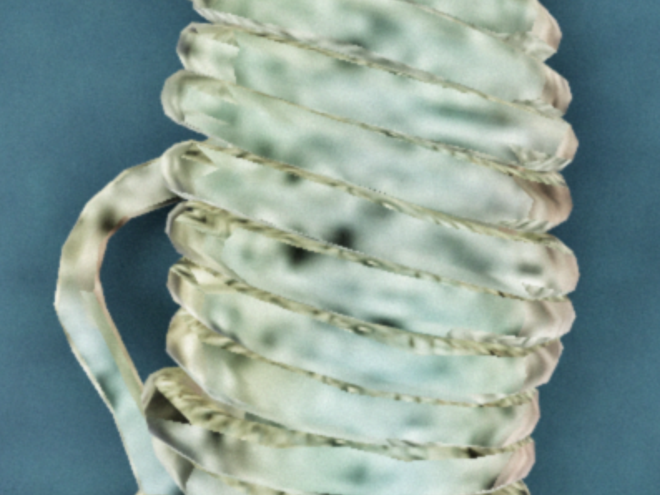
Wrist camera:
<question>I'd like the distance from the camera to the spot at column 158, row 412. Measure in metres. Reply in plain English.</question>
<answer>The z-distance from the camera to the spot at column 158, row 412 is 0.134 metres.</answer>
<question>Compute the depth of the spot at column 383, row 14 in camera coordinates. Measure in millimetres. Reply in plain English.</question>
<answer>The spot at column 383, row 14 is at a depth of 114 millimetres.</answer>
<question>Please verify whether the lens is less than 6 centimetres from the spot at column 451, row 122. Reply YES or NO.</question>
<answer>NO</answer>
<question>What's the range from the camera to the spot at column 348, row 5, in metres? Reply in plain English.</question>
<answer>The spot at column 348, row 5 is at a depth of 0.114 metres.</answer>
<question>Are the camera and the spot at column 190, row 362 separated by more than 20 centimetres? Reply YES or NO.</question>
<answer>NO</answer>
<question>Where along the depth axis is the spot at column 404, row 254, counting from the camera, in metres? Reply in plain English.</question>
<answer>The range from the camera to the spot at column 404, row 254 is 0.117 metres.</answer>
